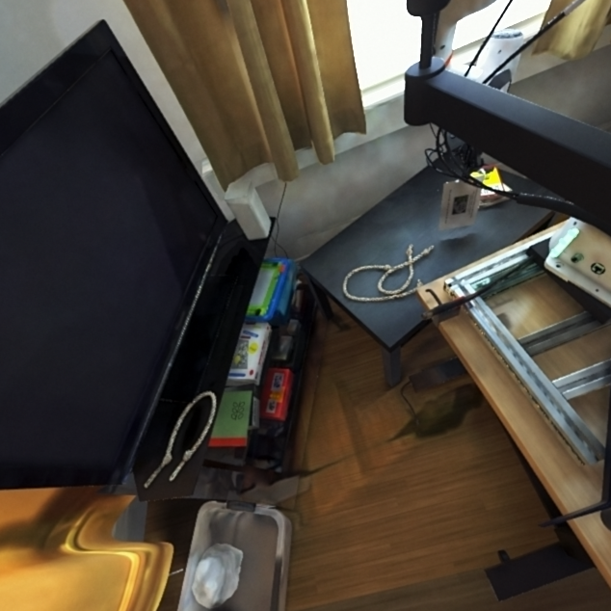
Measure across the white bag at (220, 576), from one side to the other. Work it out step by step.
Physical size ≈ 16.0 cm
Opposite edges: (195, 570), (238, 581)
Size in the image = sqrt((238 - 195)^2 + (581 - 570)^2) = 44 px
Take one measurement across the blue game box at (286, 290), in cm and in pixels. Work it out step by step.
Physical size ≈ 31.9 cm
Opposite edges: (275, 325), (295, 264)
Size in the image = sqrt((295 - 275)^2 + (325 - 264)^2) = 64 px
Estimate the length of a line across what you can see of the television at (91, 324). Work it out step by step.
Physical size ≈ 108.4 cm
Opposite edges: (91, 26), (91, 486)
Size in the image = 486 - 26 = 460 px
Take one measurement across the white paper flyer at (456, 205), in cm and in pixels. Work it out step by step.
Physical size ≈ 13.5 cm
Opposite edges: (441, 204), (477, 208)
Size in the image = sqrt((477 - 441)^2 + (208 - 204)^2) = 36 px
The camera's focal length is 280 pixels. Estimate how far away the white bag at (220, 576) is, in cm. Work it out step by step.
Depth = focal length * physical size / size in the image = 280 * 16.0 / 44 = 101.8 cm
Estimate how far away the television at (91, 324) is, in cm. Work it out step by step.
Depth = focal length * physical size / size in the image = 280 * 108.4 / 460 = 66.0 cm
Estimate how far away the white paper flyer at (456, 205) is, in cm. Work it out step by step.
Depth = focal length * physical size / size in the image = 280 * 13.5 / 36 = 105.0 cm
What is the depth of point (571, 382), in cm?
49.3
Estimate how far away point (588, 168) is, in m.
0.140
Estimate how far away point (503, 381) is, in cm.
55.5
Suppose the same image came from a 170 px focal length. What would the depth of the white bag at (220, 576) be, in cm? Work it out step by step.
Depth = focal length * physical size / size in the image = 170 * 16.0 / 44 = 61.8 cm
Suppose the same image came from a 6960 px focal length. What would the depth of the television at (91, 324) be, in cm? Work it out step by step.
Depth = focal length * physical size / size in the image = 6960 * 108.4 / 460 = 1640.1 cm
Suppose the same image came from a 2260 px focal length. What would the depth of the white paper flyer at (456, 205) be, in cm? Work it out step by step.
Depth = focal length * physical size / size in the image = 2260 * 13.5 / 36 = 847.5 cm
